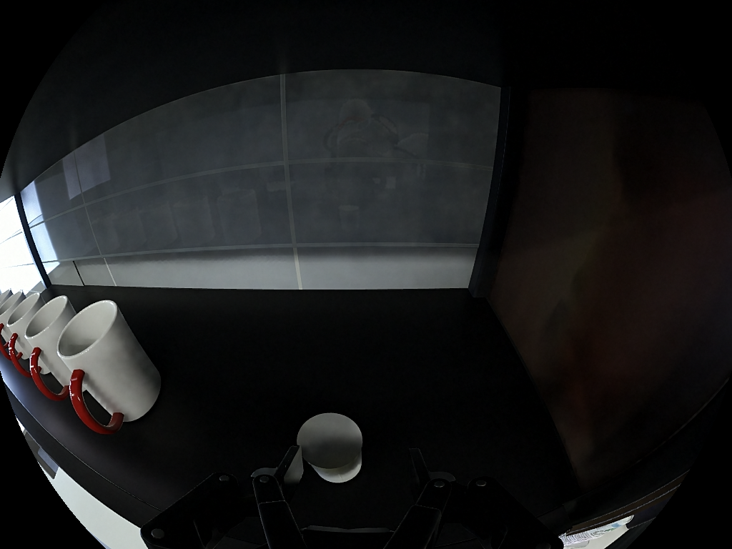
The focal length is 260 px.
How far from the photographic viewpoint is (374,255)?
333 mm

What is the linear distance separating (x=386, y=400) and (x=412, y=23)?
27.7cm

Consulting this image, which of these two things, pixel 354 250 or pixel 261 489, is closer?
pixel 261 489

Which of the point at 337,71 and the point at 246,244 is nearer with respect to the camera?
the point at 337,71

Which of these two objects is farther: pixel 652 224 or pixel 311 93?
pixel 311 93

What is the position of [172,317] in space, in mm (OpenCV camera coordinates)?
(-271, 60, 292)

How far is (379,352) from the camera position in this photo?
10.35 inches

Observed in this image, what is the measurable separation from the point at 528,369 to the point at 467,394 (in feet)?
0.292

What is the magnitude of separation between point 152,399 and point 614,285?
0.416 m

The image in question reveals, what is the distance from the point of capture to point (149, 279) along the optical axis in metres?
0.341

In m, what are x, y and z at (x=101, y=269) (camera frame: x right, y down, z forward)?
(-0.521, -0.009, 0.325)

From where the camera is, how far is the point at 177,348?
24.7 centimetres

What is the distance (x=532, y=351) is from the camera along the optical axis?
236 mm

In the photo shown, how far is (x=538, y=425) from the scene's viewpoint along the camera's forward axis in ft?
0.573

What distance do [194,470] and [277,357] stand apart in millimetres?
145

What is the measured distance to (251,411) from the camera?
0.196 meters

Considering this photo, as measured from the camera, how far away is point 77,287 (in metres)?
0.331
